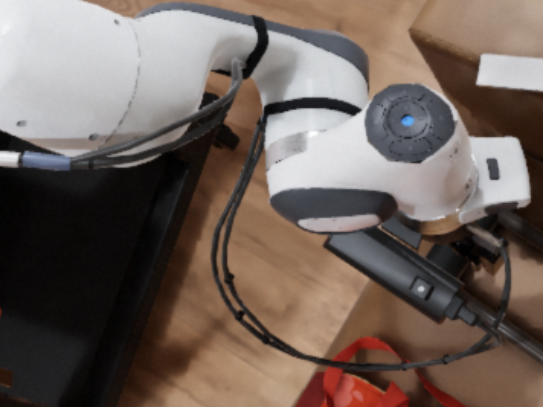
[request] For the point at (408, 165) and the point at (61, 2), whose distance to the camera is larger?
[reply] point at (408, 165)
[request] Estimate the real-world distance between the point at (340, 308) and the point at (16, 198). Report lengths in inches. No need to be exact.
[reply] 22
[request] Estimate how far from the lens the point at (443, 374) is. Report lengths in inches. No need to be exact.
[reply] 48
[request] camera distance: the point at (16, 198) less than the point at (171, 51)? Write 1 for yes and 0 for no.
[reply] 0
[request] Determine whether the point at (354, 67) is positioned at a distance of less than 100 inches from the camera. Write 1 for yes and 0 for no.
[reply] 1
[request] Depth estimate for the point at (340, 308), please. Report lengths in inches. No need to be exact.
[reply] 71
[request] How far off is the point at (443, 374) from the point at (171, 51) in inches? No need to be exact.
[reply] 22
